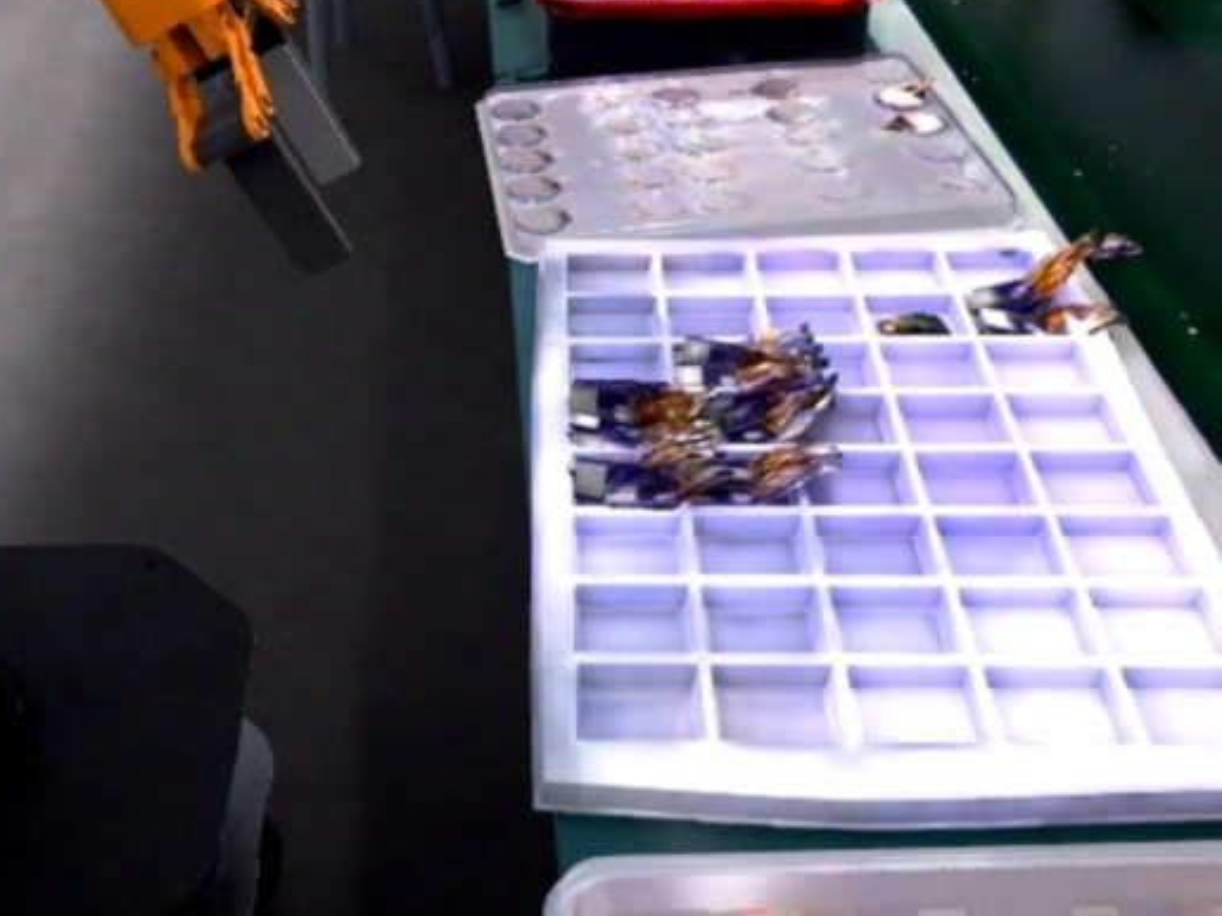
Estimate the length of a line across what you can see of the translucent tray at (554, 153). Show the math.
True size ~ 34.6 cm
Edges: (488, 169), (972, 138)
Apparent size = sqrt((972 - 488)**2 + (169 - 138)**2) = 485 px
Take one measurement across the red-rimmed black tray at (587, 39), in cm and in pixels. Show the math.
True size ~ 25.1 cm
Edges: (546, 23), (868, 23)
Apparent size = 868 - 546 = 322 px
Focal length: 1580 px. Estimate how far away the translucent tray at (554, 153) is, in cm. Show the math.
Distance from the camera = focal length * true size / apparent size = 1580 * 34.6 / 485 = 112.7 cm
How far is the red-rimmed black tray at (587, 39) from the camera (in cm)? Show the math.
Distance from the camera = focal length * true size / apparent size = 1580 * 25.1 / 322 = 123.2 cm
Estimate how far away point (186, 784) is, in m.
1.150
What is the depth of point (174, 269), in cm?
259.5
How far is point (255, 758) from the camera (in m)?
1.358
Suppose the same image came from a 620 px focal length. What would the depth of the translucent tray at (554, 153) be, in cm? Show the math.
Distance from the camera = focal length * true size / apparent size = 620 * 34.6 / 485 = 44.2 cm
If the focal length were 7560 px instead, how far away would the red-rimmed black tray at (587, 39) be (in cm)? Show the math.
Distance from the camera = focal length * true size / apparent size = 7560 * 25.1 / 322 = 589.3 cm
